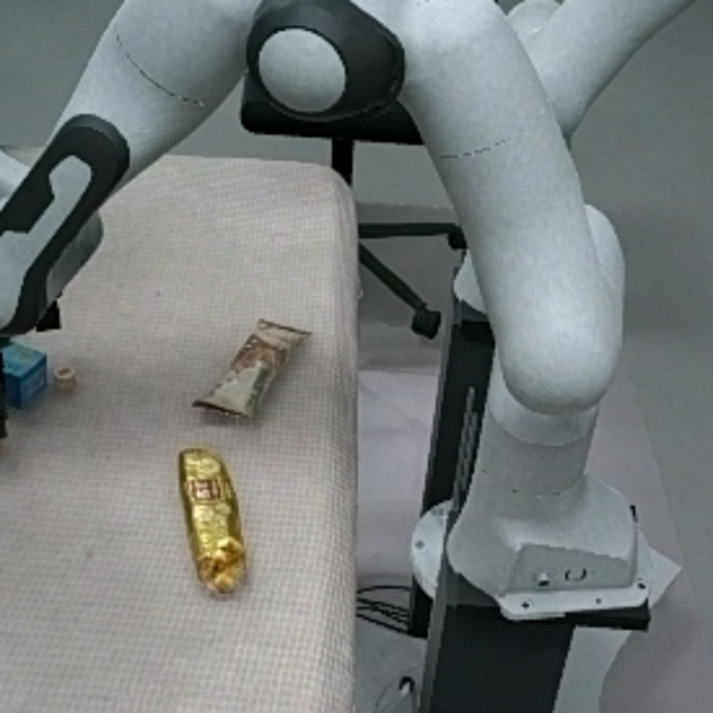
The real-world width of the golden snack packet located at (211, 493) is close to 0.05 m.
